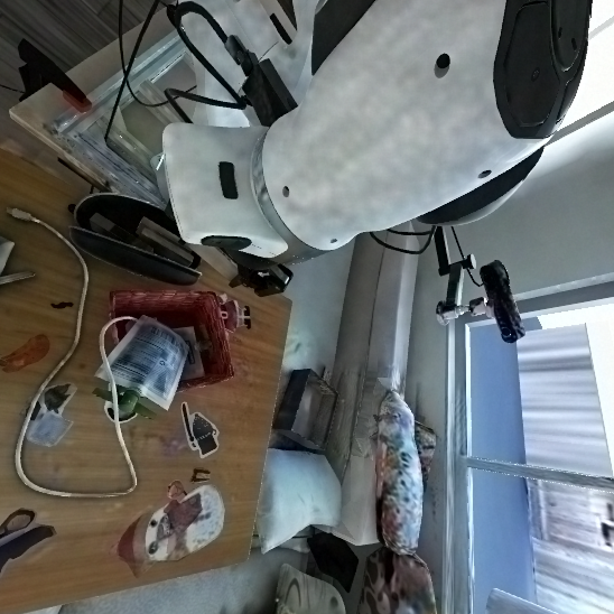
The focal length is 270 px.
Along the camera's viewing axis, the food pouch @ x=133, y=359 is 30 cm out.
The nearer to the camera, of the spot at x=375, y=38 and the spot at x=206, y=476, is the spot at x=375, y=38.
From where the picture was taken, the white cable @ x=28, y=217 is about 36 cm away.
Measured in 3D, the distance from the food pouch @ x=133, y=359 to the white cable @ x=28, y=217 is 22 cm.
